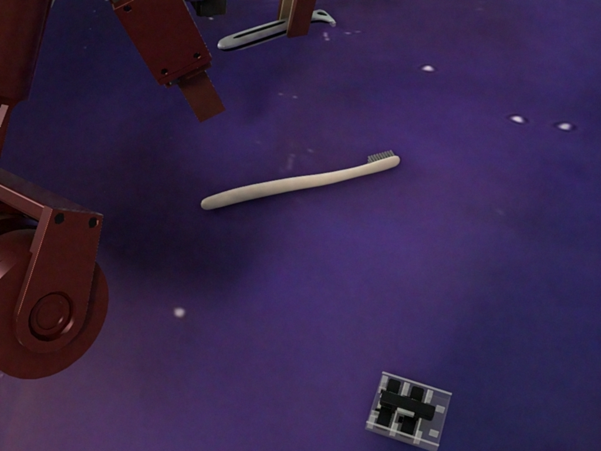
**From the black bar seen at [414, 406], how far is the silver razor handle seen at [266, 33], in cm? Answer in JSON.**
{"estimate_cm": 41.0}

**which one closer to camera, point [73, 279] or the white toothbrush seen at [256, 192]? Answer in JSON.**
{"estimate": "point [73, 279]"}

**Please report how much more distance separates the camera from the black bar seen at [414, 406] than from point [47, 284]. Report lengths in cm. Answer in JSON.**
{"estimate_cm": 20.4}

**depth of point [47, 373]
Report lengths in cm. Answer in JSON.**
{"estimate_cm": 38.2}

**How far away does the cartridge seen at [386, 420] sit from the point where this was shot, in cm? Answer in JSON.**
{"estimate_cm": 56.8}

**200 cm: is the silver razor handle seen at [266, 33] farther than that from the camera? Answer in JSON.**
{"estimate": false}

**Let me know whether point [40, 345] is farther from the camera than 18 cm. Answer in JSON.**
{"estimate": true}

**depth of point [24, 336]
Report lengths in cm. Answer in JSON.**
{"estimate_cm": 36.3}

